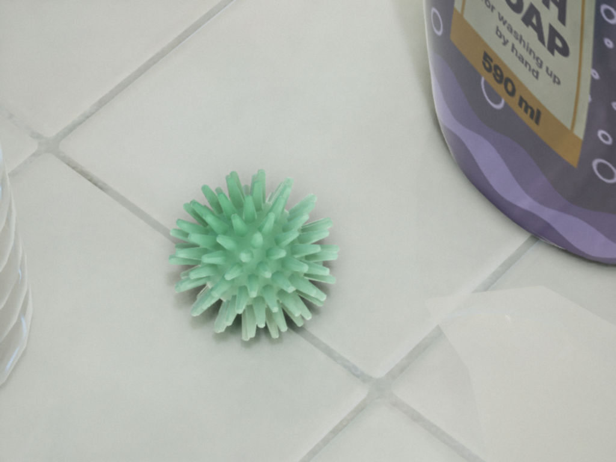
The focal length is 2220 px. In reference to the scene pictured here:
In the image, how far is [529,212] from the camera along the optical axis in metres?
0.536

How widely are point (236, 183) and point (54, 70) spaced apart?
8.6 cm

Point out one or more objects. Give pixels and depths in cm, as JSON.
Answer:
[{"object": "small green spiky ball", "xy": [263, 248], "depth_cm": 50.7}]

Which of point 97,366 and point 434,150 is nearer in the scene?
point 97,366

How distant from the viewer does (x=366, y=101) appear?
0.570m

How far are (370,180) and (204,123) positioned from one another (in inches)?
1.84

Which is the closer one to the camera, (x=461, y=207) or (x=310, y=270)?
(x=310, y=270)

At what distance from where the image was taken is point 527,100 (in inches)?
20.17

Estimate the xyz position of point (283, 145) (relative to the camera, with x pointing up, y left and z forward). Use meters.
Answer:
(0.022, 0.006, 0.562)

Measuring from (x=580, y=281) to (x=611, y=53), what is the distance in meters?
0.079

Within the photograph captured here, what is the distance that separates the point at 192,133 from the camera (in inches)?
22.26

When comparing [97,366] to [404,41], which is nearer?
[97,366]

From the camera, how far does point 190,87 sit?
1.886 feet

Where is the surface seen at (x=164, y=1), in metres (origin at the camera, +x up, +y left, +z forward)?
(0.061, 0.038, 0.593)

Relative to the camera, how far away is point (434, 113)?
0.567m

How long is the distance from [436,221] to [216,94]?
0.070 metres

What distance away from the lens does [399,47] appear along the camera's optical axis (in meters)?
0.581

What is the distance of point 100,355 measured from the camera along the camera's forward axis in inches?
20.67
